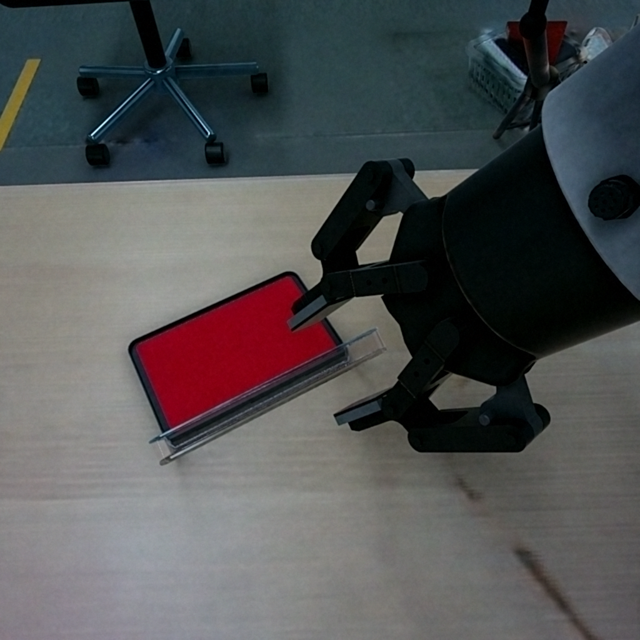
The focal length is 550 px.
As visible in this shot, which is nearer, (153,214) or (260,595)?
(260,595)

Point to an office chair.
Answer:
[155,80]

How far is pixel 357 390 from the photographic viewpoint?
0.357 meters

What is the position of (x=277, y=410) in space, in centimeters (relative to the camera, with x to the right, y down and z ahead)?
(-2.7, 5.8, 35.1)

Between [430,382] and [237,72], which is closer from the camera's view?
[430,382]

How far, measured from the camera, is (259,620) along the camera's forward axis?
0.945 feet

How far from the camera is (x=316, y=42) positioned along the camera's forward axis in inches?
70.09

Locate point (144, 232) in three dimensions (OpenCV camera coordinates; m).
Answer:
(-0.138, -0.069, 0.434)

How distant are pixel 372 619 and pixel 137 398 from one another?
193mm

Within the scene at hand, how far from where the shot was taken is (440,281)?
0.225m

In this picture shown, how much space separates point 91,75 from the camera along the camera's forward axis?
1583 millimetres

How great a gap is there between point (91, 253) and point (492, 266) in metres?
0.339

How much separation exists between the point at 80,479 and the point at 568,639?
283 millimetres

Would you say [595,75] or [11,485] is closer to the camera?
[595,75]

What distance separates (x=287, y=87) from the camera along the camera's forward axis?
1659 millimetres

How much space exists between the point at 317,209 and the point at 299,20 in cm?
168.5

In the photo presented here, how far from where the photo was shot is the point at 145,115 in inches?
63.19

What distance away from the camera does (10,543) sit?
0.312 meters
